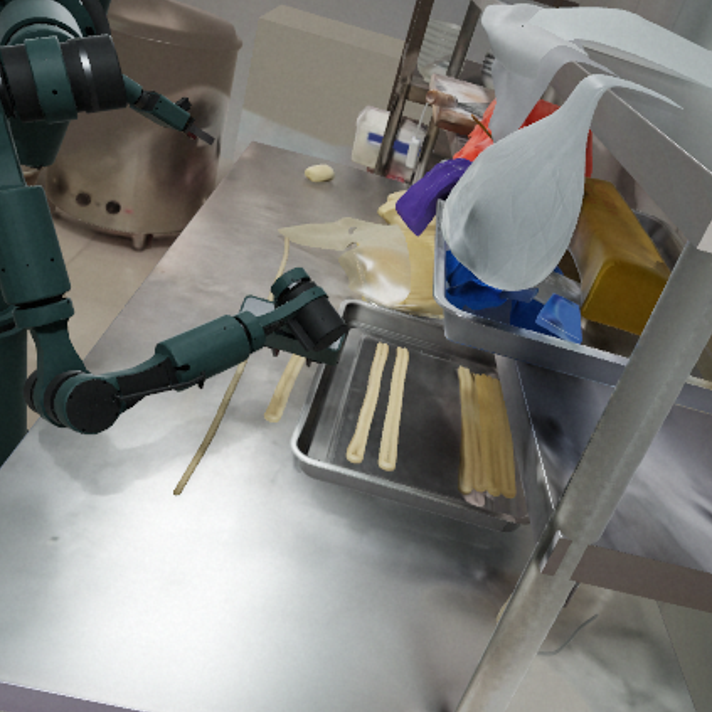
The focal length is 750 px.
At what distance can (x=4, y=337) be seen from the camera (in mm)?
1253

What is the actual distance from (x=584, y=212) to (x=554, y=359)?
36.4 cm

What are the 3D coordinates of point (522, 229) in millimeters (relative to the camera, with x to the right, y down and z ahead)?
(153, -116, 677)

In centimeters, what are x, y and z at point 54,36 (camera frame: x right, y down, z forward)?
(-31.3, -33.2, 77.8)

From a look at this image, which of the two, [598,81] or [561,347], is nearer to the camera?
[598,81]

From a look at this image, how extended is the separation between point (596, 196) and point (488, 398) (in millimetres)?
385

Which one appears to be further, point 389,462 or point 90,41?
point 389,462

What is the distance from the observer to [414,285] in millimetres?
1486

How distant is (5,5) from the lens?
34.18 inches

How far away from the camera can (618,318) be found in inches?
33.22

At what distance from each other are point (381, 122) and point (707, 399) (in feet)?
5.657

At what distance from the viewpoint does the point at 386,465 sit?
41.40 inches

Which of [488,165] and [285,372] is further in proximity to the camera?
[285,372]

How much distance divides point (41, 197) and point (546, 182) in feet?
1.652

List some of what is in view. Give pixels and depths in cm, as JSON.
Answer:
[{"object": "steel baking tray", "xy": [419, 433], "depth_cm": 115.2}, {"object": "white plastic bag", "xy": [514, 239], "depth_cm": 68.3}, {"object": "white plastic sheet", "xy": [547, 47], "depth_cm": 81.0}, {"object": "white container", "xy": [367, 137], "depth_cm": 229.9}]

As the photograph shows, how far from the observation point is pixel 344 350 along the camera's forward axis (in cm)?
130.8

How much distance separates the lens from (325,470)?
0.986 metres

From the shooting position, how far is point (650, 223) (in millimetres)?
1233
